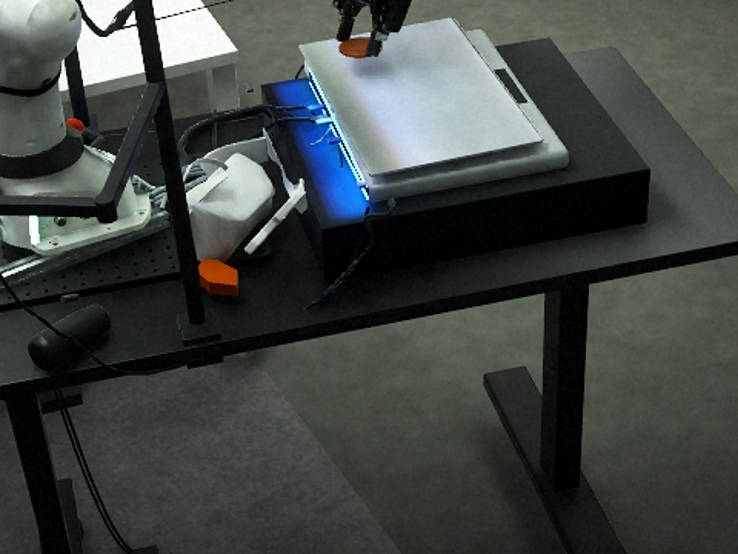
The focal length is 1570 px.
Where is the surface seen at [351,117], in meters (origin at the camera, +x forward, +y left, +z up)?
(2.281, 0.026, 0.230)

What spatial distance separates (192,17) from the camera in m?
3.032

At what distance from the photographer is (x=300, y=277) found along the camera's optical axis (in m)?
2.209

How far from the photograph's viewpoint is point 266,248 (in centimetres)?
224.8

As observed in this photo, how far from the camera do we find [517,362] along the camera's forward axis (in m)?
3.308

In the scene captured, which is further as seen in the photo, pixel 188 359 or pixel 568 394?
pixel 568 394

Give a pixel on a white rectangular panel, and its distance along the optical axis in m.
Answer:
(460, 136), 2.226 m

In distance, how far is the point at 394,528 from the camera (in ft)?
9.630

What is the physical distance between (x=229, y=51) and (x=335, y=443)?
80.2cm

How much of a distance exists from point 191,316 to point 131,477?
105.5 centimetres

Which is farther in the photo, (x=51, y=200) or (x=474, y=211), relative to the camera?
(x=474, y=211)

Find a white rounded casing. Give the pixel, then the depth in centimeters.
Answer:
(214,239), 218.3 centimeters

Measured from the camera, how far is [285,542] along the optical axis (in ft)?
9.581

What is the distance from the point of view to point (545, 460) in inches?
113.18

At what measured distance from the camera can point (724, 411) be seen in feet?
10.345

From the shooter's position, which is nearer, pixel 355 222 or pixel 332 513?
pixel 355 222

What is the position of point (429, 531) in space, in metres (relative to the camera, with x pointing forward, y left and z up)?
(2.925, -0.113, -0.473)

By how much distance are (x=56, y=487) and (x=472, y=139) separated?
90.6cm

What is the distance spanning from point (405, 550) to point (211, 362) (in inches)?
35.56
